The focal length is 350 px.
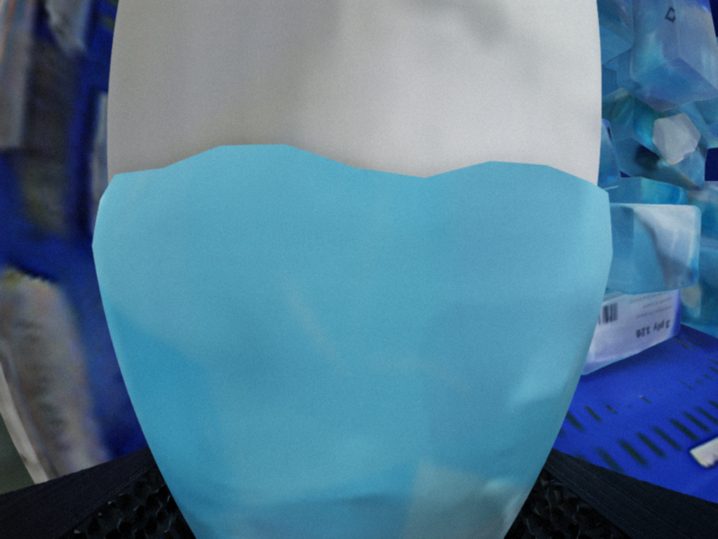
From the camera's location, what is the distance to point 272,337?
3.6 cm

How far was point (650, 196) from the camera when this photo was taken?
27.6 cm

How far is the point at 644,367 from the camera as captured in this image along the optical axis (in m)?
0.265

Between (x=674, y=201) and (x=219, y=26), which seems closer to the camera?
(x=219, y=26)

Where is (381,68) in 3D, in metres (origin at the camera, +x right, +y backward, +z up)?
(0.002, -0.031, 0.020)

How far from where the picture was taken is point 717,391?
19.0 cm

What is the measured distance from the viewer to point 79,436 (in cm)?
10.9

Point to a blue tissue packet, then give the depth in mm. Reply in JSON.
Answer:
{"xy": [400, 366], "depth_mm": 37}

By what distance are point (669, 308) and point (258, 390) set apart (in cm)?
38.0

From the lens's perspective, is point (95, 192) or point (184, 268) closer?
point (184, 268)

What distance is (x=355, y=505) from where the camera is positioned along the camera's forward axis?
0.148ft

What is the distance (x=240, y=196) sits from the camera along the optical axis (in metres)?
0.032

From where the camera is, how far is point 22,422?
8.3 cm

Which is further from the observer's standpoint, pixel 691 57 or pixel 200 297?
pixel 691 57

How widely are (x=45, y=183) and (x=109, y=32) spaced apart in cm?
9.6

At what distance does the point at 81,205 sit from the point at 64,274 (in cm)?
3.3

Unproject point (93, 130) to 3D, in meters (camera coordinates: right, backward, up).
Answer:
(-0.130, -0.129, 0.068)
